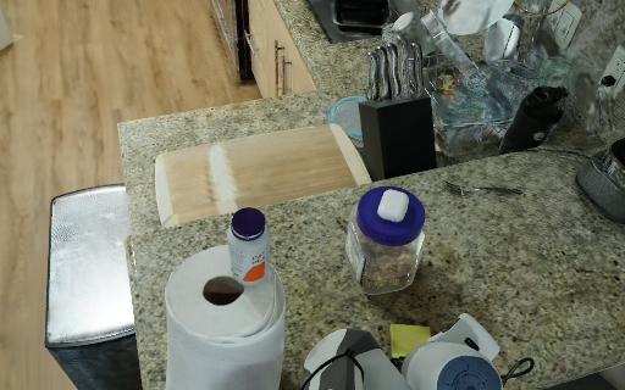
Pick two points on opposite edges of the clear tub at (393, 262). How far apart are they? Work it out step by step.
True size ≈ 13.4 cm
Edge pixels: (345, 244), (417, 268)
Size in the image = √((417 - 345)² + (268 - 244)²) = 76 px
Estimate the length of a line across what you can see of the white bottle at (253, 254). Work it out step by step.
True size ≈ 4.7 cm
Edge pixels: (229, 254), (269, 254)
Size in the image = 269 - 229 = 40 px
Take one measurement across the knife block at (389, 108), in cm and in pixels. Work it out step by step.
True size ≈ 16.7 cm
Edge pixels: (358, 111), (431, 105)
Size in the image = √((431 - 358)² + (111 - 105)²) = 73 px
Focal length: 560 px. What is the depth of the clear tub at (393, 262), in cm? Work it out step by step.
Distance from the camera = focal length · true size / size in the image = 560 · 13.4 / 76 = 98.7 cm
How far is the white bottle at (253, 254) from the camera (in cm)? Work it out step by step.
Distance from the camera = focal length · true size / size in the image = 560 · 4.7 / 40 = 65.8 cm
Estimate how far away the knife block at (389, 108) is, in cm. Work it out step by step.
Distance from the camera = focal length · true size / size in the image = 560 · 16.7 / 73 = 128.1 cm
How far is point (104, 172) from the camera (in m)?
2.468
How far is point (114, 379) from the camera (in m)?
1.428
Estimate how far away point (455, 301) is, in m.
1.019
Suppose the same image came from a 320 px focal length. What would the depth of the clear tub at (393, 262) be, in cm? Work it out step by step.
Distance from the camera = focal length · true size / size in the image = 320 · 13.4 / 76 = 56.4 cm
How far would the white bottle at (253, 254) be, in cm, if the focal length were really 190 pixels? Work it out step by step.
Distance from the camera = focal length · true size / size in the image = 190 · 4.7 / 40 = 22.3 cm
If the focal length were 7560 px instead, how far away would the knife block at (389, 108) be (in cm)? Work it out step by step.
Distance from the camera = focal length · true size / size in the image = 7560 · 16.7 / 73 = 1729.5 cm
